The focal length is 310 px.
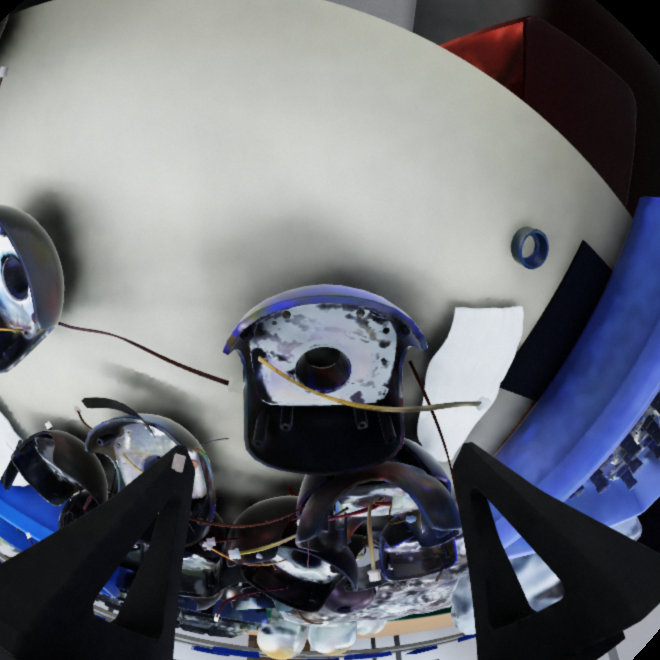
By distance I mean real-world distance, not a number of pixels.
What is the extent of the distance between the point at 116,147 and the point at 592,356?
0.858 feet

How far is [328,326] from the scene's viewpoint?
11.9 centimetres

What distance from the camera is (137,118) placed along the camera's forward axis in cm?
9.0

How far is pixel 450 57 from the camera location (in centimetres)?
8.7

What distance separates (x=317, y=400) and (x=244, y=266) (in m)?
0.067

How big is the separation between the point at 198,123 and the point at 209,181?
0.026 m

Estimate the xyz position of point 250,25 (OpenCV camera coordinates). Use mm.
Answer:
(-28, -121, 77)

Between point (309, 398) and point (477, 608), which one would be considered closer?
point (477, 608)

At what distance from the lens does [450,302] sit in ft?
0.456

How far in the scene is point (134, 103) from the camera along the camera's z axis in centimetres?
8.7

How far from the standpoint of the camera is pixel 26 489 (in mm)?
187

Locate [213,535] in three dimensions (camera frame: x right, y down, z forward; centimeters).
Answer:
(-7.6, 13.7, 16.4)

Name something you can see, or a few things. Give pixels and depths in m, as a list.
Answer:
- open black housing (48, 464): 0.161 m

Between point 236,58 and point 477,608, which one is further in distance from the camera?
point 236,58

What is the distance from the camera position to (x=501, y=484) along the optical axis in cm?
6.6

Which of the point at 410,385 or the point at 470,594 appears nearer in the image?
the point at 410,385

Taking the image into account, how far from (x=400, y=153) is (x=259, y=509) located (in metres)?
0.204

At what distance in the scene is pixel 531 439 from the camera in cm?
16.1
